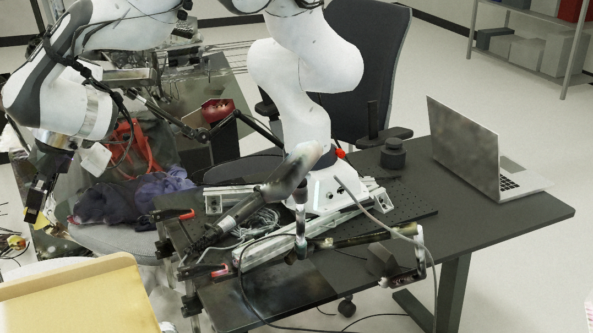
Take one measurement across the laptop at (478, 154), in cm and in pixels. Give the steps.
Real size ≈ 36.9 cm
Edge pixels: (428, 120), (534, 193)
Apparent size = √((534 − 428)² + (193 − 120)²) = 129 px
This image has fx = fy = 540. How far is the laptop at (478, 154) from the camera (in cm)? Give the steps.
Depth = focal length × real size ÷ apparent size = 540 × 36.9 ÷ 129 = 154.5 cm
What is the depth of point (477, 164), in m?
1.47
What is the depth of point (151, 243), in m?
1.71
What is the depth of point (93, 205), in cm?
177.4
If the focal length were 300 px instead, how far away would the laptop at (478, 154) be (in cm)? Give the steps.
Depth = focal length × real size ÷ apparent size = 300 × 36.9 ÷ 129 = 85.8 cm
